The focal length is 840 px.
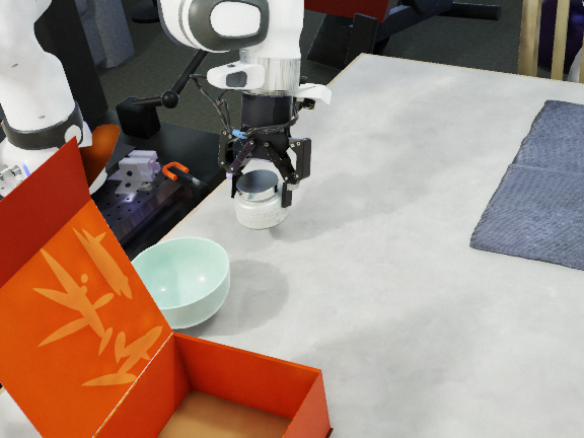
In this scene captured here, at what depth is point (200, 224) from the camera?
4.423 ft

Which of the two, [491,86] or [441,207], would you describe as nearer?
[441,207]

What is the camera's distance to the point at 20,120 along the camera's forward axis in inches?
51.28

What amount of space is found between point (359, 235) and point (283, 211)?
0.401ft

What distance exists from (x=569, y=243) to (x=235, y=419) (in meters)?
0.529

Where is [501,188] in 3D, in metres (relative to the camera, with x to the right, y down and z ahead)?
(0.325, -0.048, 1.307)

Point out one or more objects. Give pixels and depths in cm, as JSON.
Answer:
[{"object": "silver lid", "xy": [263, 183], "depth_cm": 123.3}, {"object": "orange box", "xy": [75, 351], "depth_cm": 88.5}, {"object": "wooden chair", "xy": [526, 58], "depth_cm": 190.1}]

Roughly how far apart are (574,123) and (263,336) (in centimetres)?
67.2

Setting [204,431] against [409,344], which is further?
[409,344]

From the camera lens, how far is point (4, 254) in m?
0.807

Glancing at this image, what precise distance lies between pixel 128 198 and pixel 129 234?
0.246 ft

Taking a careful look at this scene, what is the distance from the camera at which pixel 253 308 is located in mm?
1171

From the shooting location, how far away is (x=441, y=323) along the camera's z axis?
1.097 meters

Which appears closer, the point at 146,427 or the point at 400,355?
the point at 146,427

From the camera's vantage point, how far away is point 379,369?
104.9 centimetres

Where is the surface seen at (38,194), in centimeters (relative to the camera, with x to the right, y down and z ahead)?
(-25.5, -2.5, 83.1)

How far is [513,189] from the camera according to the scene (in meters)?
1.300

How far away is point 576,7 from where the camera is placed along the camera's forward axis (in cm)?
229.1
